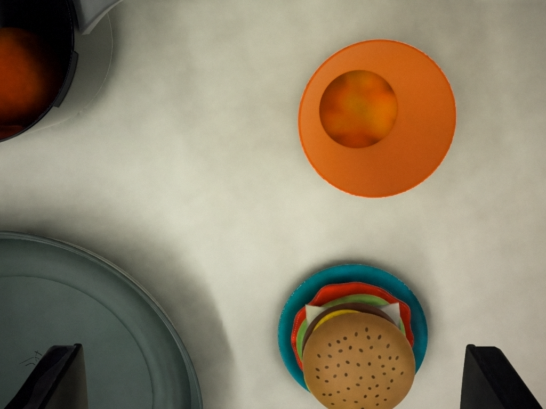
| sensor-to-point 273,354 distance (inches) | 16.1 |
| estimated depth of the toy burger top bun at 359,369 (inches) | 13.1 |
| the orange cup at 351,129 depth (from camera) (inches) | 14.5 |
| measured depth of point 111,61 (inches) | 14.4 |
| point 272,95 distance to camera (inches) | 14.5 |
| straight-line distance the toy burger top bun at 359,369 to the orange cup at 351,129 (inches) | 5.7 |
